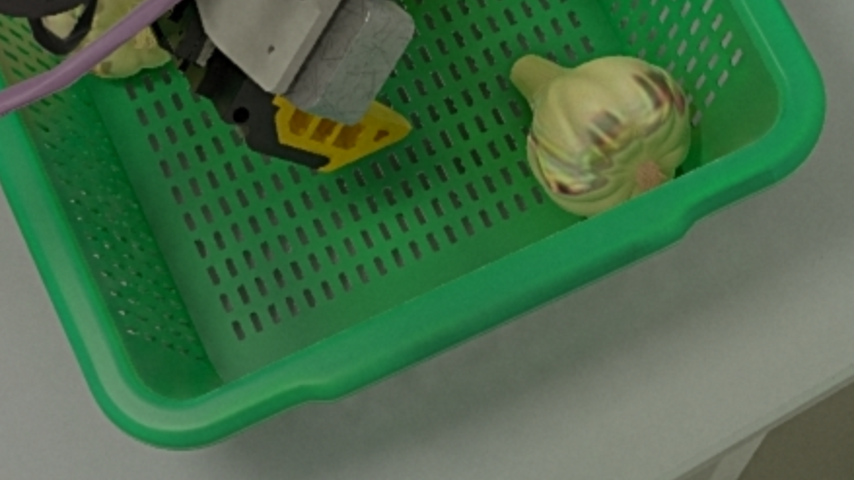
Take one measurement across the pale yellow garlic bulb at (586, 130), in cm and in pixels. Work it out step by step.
True span ≈ 6.1 cm
Endpoints: (527, 143), (688, 108)
Span in pixels = √((688 - 527)² + (143 - 108)²) = 165 px
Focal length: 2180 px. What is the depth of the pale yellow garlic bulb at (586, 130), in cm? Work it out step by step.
Distance = focal length · true span / span in pixels = 2180 · 6.1 / 165 = 80.6 cm
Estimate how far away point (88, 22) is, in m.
0.710
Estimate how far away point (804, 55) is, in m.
0.753
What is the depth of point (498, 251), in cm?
83.9
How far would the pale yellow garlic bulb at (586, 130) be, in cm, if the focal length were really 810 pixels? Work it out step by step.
Distance = focal length · true span / span in pixels = 810 · 6.1 / 165 = 29.9 cm
